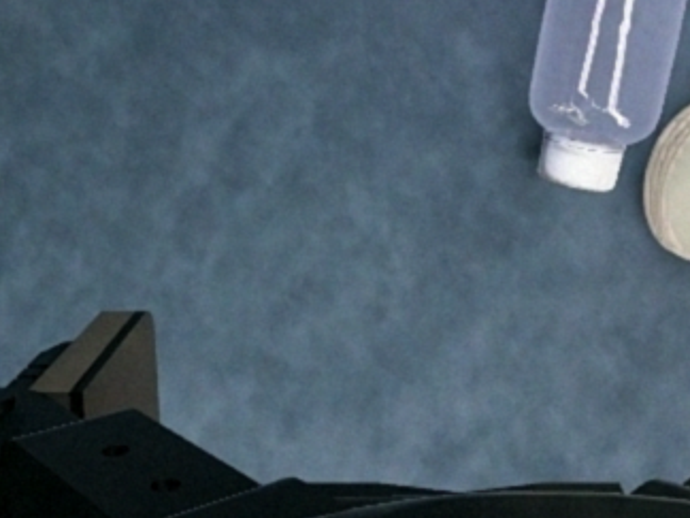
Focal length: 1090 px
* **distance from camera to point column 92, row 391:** 13 cm
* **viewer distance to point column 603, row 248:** 49 cm
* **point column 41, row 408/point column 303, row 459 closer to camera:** point column 41, row 408
